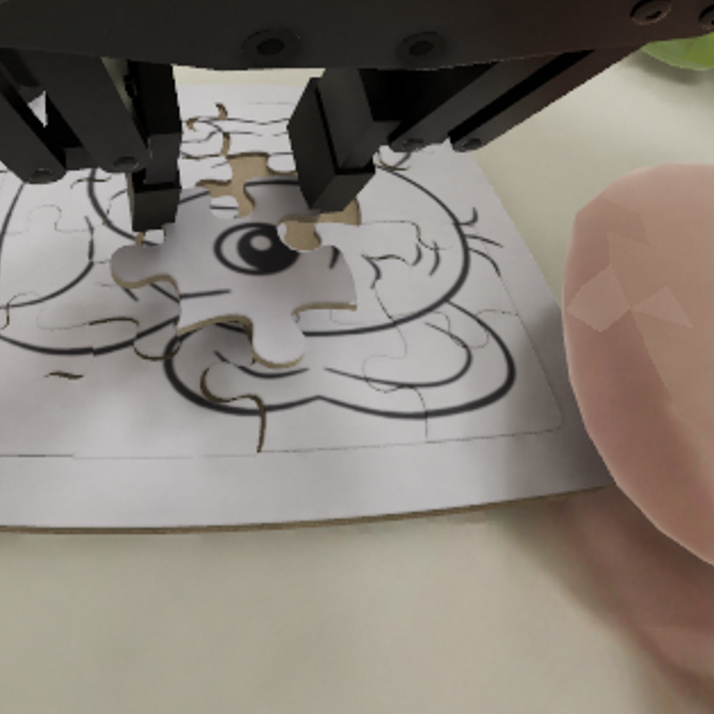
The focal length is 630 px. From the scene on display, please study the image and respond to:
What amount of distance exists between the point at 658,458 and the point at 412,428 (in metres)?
0.042

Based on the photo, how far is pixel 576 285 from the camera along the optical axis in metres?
0.103

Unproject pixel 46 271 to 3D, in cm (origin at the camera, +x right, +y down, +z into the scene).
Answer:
(-6.0, -1.7, 11.1)

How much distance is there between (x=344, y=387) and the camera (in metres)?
0.108

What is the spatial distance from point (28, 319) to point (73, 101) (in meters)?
0.062

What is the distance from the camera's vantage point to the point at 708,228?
91mm

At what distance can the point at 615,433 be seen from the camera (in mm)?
88

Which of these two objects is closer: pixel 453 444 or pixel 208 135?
pixel 453 444

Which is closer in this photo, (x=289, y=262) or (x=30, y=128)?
(x=30, y=128)

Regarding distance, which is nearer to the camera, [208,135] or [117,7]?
[117,7]

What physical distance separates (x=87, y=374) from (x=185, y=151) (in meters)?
0.071

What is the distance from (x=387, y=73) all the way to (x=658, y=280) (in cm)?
5.0

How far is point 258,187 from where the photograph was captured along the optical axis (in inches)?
4.16

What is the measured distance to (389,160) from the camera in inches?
6.13

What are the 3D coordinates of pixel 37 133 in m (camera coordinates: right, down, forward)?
(-0.034, -0.024, 0.058)

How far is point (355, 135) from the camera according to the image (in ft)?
0.277

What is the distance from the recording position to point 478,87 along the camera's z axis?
0.071 meters
